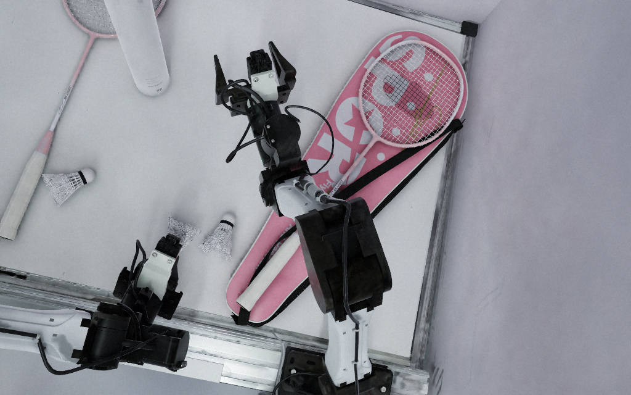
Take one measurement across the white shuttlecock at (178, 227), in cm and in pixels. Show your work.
Physical size ≈ 5.6 cm
Endpoints: (168, 217), (190, 241)
Size in pixels = √((190 - 168)² + (241 - 217)²) = 33 px
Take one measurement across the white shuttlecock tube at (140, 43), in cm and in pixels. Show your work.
Physical size ≈ 6.5 cm
Endpoints: (123, 50), (160, 36)
Size in pixels = √((160 - 123)² + (50 - 36)²) = 40 px
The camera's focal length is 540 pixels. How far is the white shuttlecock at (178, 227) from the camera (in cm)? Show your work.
Distance from the camera = focal length · physical size / size in pixels = 540 · 5.6 / 33 = 91.6 cm
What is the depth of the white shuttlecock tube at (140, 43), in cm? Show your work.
Distance from the camera = focal length · physical size / size in pixels = 540 · 6.5 / 40 = 87.8 cm
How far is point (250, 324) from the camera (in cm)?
95.8
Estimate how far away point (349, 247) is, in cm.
66.8
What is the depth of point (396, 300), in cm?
104.0
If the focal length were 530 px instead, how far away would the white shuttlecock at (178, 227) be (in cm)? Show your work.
Distance from the camera = focal length · physical size / size in pixels = 530 · 5.6 / 33 = 89.9 cm
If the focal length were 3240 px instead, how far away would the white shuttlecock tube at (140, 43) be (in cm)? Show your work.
Distance from the camera = focal length · physical size / size in pixels = 3240 · 6.5 / 40 = 526.5 cm
